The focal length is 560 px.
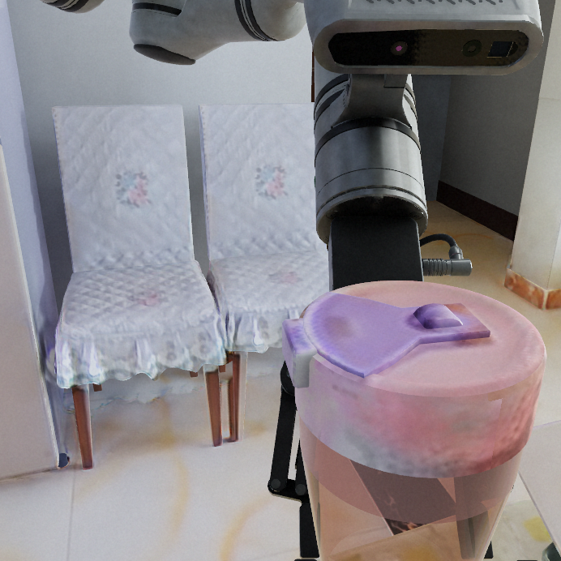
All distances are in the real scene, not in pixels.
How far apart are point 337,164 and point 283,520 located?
1411 millimetres

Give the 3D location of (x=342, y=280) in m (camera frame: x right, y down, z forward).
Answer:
(0.029, 0.000, 0.259)

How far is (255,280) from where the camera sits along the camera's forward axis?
1.772 metres

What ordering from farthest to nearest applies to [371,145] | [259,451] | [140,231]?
[140,231]
[259,451]
[371,145]

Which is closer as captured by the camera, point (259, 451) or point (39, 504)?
point (39, 504)

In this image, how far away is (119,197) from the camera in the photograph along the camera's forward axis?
182.1 centimetres

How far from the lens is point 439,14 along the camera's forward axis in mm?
214

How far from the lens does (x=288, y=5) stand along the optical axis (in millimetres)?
393

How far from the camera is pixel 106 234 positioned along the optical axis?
184.3 centimetres

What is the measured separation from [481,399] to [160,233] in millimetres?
1814

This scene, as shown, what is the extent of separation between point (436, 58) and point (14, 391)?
155.6 cm

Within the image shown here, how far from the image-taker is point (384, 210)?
0.272 m

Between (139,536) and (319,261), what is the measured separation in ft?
3.284

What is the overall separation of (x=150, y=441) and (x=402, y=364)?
177.6 centimetres

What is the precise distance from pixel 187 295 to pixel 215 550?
692 millimetres

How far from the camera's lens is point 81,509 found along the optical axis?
1.540m

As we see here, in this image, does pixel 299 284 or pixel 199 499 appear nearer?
pixel 199 499

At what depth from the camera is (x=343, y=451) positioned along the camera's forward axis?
0.159m

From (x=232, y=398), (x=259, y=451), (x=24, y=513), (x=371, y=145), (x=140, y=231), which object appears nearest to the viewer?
(x=371, y=145)

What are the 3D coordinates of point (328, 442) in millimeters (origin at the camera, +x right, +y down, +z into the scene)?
(14, 47, 163)

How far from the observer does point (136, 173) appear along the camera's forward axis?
181.6 cm

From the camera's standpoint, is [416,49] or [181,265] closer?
[416,49]

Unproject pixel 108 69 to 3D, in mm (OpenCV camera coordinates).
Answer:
(-577, -708, 1896)
